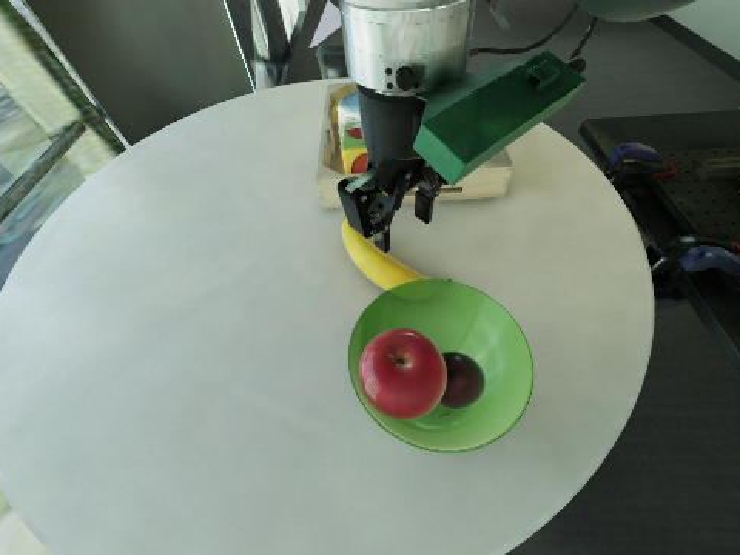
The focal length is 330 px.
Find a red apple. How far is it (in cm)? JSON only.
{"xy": [412, 380], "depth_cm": 25.5}
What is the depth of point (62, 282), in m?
0.475
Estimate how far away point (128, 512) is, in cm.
30.3
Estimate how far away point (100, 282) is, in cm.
47.0
